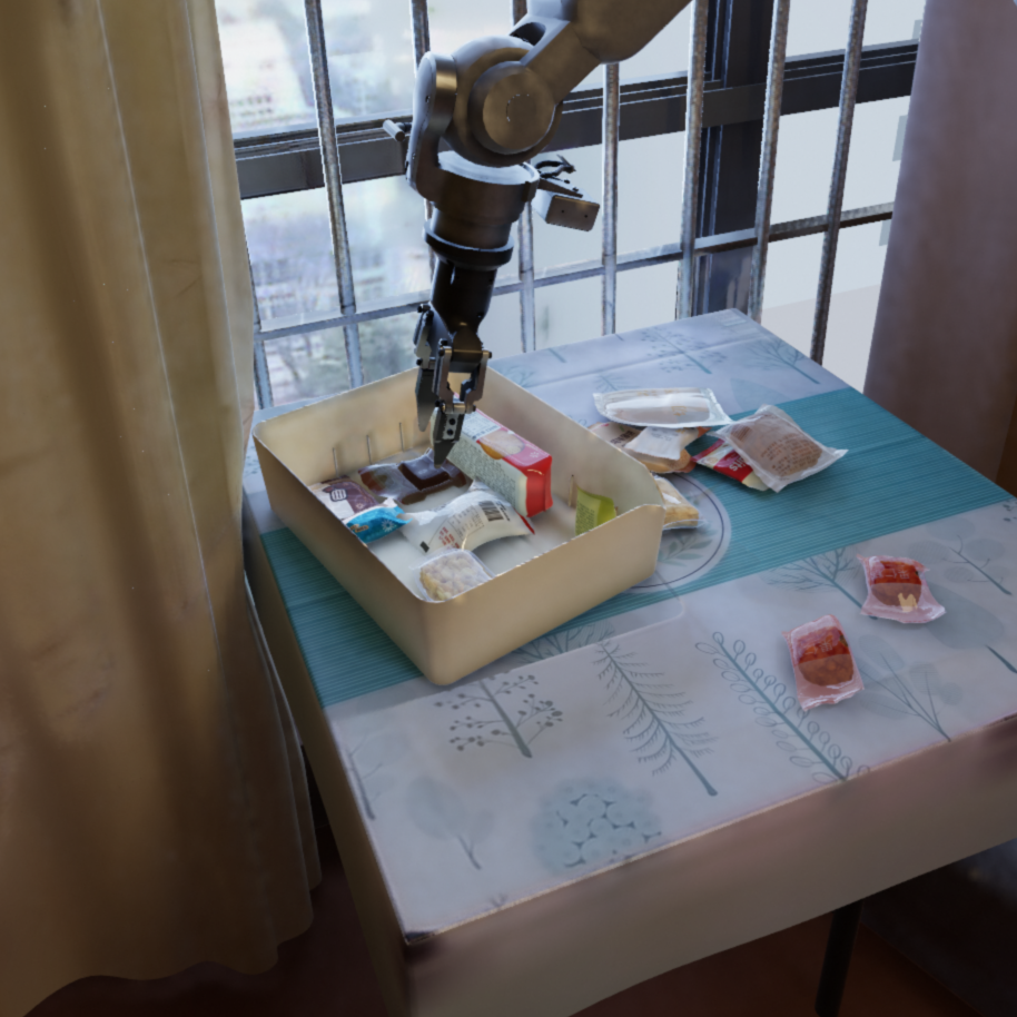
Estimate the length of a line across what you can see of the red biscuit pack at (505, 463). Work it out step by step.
Actual size: about 5.7 cm
Edge pixels: (489, 488), (523, 438)
Size in pixels = sqrt((523 - 489)^2 + (488 - 438)^2) = 60 px
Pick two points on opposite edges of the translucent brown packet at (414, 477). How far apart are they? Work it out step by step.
Actual size: about 8.7 cm
Edge pixels: (371, 490), (452, 466)
Size in pixels = sqrt((452 - 371)^2 + (490 - 466)^2) = 84 px
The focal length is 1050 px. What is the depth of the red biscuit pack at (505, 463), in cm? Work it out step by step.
Depth = focal length * actual size / size in pixels = 1050 * 5.7 / 60 = 99.8 cm
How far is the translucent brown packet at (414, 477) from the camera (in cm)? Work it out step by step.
Depth = focal length * actual size / size in pixels = 1050 * 8.7 / 84 = 108.8 cm
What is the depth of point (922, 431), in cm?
143.8
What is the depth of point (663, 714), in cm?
77.1
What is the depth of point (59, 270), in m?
0.857
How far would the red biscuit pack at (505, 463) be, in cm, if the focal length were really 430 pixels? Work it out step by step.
Depth = focal length * actual size / size in pixels = 430 * 5.7 / 60 = 40.9 cm
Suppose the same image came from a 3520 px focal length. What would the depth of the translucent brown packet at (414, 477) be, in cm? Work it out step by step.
Depth = focal length * actual size / size in pixels = 3520 * 8.7 / 84 = 364.6 cm
